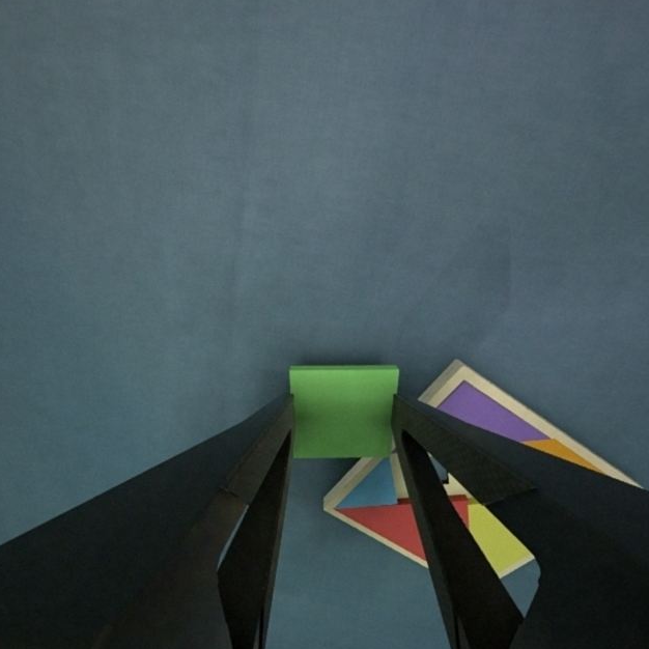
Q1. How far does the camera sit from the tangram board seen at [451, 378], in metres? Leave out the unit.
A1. 0.111

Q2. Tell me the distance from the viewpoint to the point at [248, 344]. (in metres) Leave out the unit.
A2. 0.123

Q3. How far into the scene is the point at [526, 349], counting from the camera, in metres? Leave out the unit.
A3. 0.110

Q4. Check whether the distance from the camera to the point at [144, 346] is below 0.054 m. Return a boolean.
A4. false

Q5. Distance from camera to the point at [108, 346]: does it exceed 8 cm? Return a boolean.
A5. true

